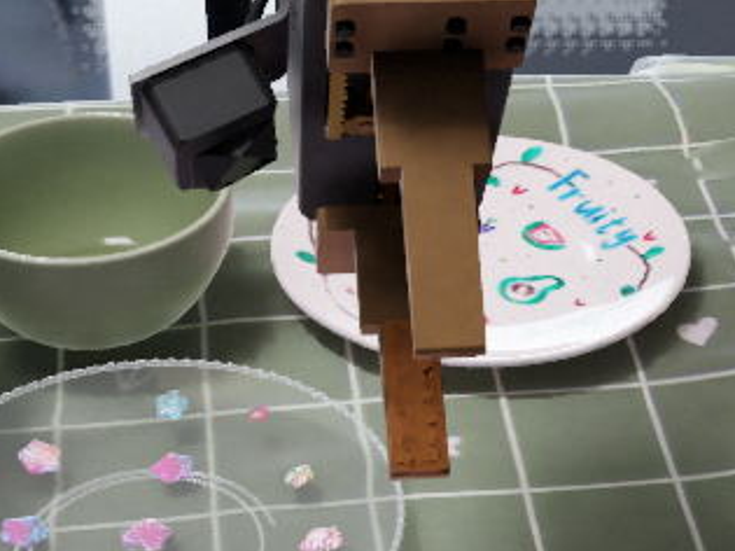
### what is the distance from camera to the surface at [351, 199] minus the distance to the surface at [374, 66]
100 mm

### what is the distance from camera to the surface at [43, 176] minus the distance to the clear plate seen at [192, 486]
97 mm

### what is the distance from camera to the surface at [220, 234] minus the distance to the surface at [416, 430]
197 mm

